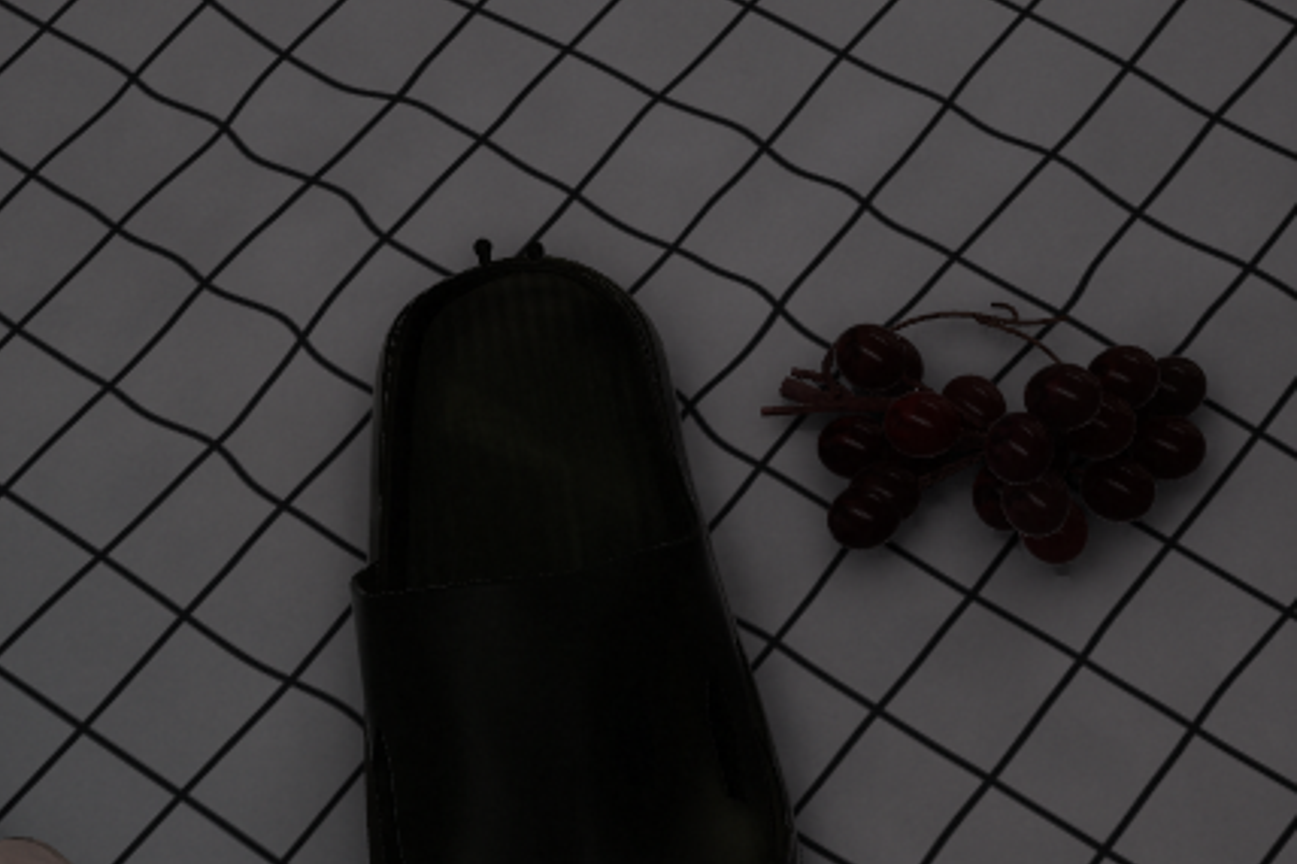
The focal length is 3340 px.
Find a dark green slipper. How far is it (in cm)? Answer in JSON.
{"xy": [550, 610], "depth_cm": 90.6}
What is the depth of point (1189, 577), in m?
0.974
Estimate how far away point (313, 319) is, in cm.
104.6
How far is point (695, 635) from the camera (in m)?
0.927
